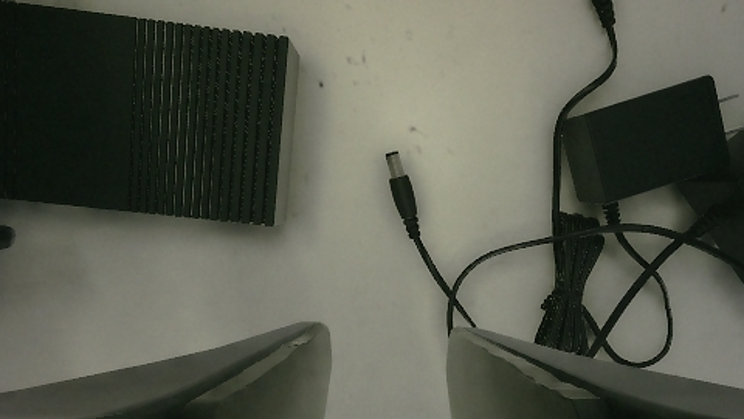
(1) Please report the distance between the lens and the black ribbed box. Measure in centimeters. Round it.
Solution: About 17 cm.
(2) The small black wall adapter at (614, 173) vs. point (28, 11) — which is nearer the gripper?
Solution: The small black wall adapter at (614, 173).
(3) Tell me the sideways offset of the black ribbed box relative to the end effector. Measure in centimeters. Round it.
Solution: Left: 8 cm.
